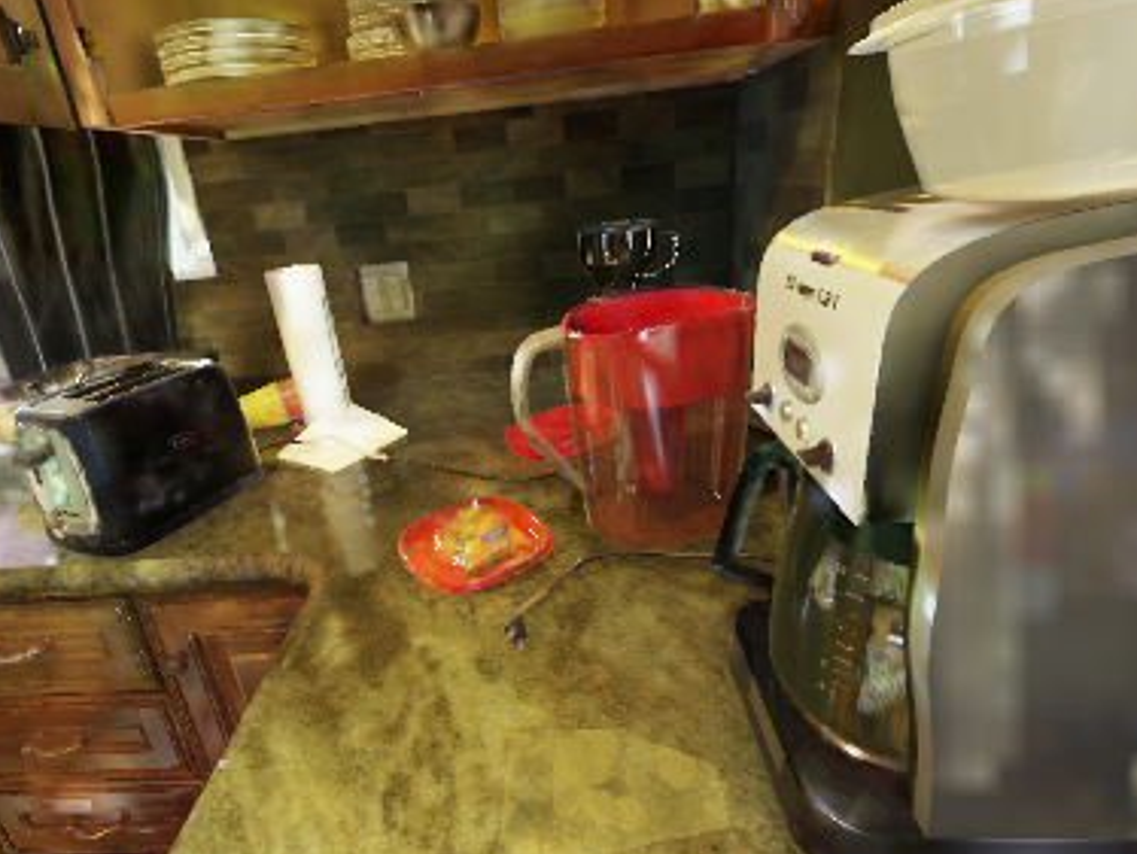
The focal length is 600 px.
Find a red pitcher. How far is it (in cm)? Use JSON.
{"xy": [636, 439], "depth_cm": 57.9}
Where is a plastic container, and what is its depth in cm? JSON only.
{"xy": [1129, 4], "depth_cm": 19.8}
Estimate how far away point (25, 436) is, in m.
0.721
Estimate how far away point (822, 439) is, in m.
0.296
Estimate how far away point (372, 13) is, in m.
0.835
